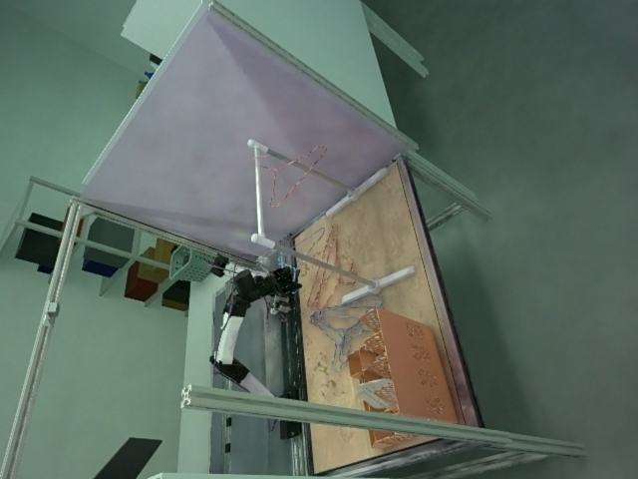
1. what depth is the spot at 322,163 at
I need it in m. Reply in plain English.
The camera is 2.04 metres from the spot at 322,163.
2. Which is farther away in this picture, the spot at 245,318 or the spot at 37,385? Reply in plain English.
The spot at 245,318.
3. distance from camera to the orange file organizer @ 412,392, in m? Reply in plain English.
The depth is 1.33 metres.
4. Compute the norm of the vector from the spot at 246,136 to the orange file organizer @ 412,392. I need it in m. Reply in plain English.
Somewhere around 1.16 metres.
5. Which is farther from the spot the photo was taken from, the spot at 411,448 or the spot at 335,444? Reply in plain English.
I'd go with the spot at 335,444.
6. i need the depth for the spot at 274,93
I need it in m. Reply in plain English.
Roughly 1.72 metres.
